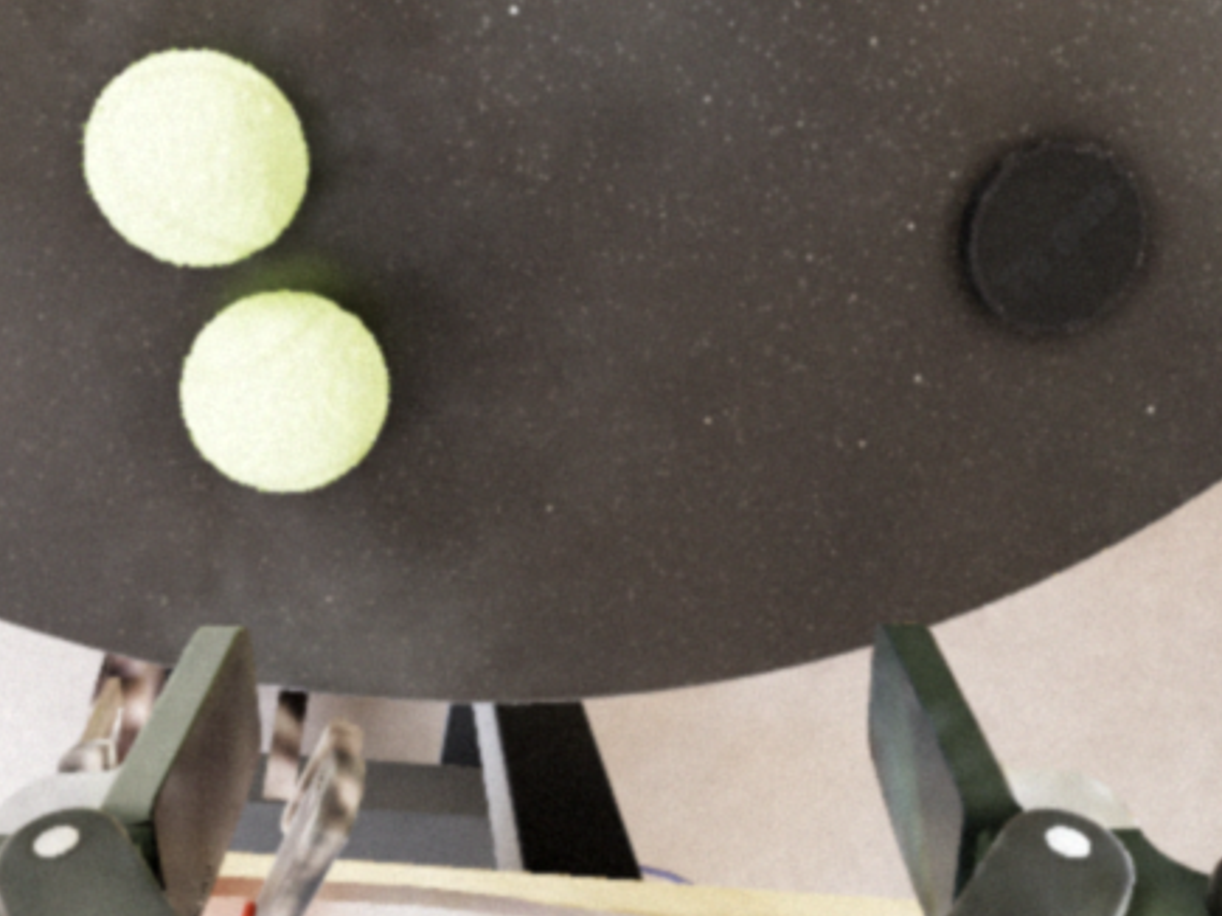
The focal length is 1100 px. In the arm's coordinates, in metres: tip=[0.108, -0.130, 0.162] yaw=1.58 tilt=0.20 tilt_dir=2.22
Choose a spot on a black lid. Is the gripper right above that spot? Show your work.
Black lid: pixel (1054, 248)
Going straight down, the gripper lands at: (456, 321)
Gap right in the image: about 0.239 m
Gap up in the image: about 0.025 m
Image right, in the arm's axes = (cos(yaw), sin(yaw)) = (cos(1.58), sin(1.58)) = (-0.009, 1.000)
Image up, in the arm's axes = (-sin(yaw), cos(yaw)) = (-1.000, -0.009)
Move = gap right * image right + gap up * image up = 0.239 * (-0.009, 1.000) + 0.025 * (-1.000, -0.009) = (-0.027, 0.239) m
Target = tip + move = (0.108, -0.130) + (-0.027, 0.239) = (0.081, 0.109) m
Length of the move = sqrt((-0.027)^2 + 0.239^2) = 0.241 m
Lined up (within 0.02 m)? 0.241 >= 0.02, so no
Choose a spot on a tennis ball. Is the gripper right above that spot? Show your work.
Tennis ball: pixel (242, 161)
Going straight down, the gripper lands at: (456, 321)
Gap right in the image: about -0.067 m
Gap up in the image: about 0.063 m
Image right, in the arm's axes = (cos(yaw), sin(yaw)) = (cos(1.58), sin(1.58)) = (-0.009, 1.000)
Image up, in the arm's axes = (-sin(yaw), cos(yaw)) = (-1.000, -0.009)
Move = gap right * image right + gap up * image up = -0.067 * (-0.009, 1.000) + 0.063 * (-1.000, -0.009) = (-0.062, -0.068) m
Target = tip + move = (0.108, -0.130) + (-0.062, -0.068) = (0.046, -0.198) m
Length of the move = sqrt((-0.062)^2 + (-0.068)^2) = 0.092 m
Lined up (within 0.02 m)? 0.092 >= 0.02, so no
